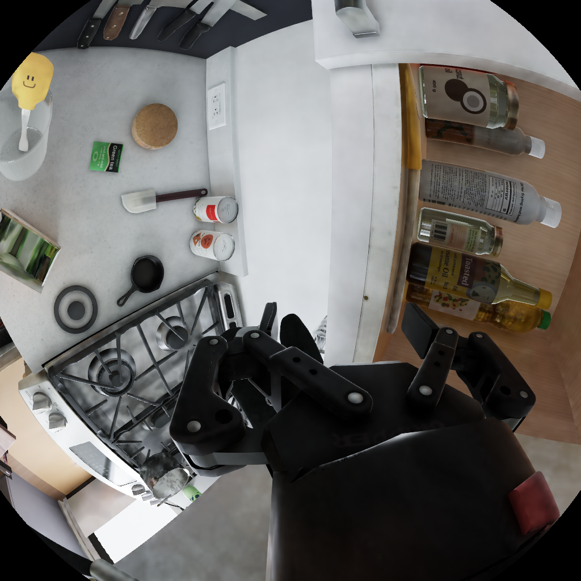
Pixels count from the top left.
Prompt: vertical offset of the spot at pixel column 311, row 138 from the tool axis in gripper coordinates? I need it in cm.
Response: The up/down offset of the spot at pixel column 311, row 138 from the tool axis, in the gripper's frame, is 20.4 cm up.

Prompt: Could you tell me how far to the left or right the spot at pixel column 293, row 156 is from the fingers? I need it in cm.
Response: For the spot at pixel column 293, row 156: 3.9 cm to the left.

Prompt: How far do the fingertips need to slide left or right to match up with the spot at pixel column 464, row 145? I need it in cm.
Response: 25.1 cm to the right, more or less.

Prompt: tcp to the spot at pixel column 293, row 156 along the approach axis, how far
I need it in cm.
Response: Around 40.7 cm forward.

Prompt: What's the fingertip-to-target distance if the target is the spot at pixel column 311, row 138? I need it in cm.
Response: It's 42.9 cm.

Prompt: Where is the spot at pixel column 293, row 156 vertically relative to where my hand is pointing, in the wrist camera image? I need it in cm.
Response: The spot at pixel column 293, row 156 is 16.7 cm up.

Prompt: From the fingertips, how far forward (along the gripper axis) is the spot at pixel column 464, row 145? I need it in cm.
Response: Roughly 20.4 cm.

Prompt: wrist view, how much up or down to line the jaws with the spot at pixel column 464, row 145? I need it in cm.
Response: Shift 19.2 cm up to line up.

